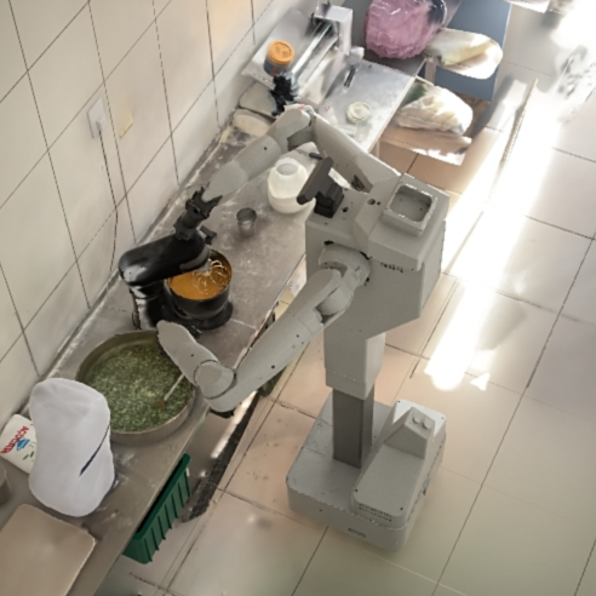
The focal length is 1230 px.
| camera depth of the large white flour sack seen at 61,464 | 377 centimeters |
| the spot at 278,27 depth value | 496 centimeters |
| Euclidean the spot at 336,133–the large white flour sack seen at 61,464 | 136 centimeters |
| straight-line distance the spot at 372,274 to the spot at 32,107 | 111 centimeters |
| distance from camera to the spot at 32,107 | 357 centimeters |
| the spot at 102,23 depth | 377 centimeters |
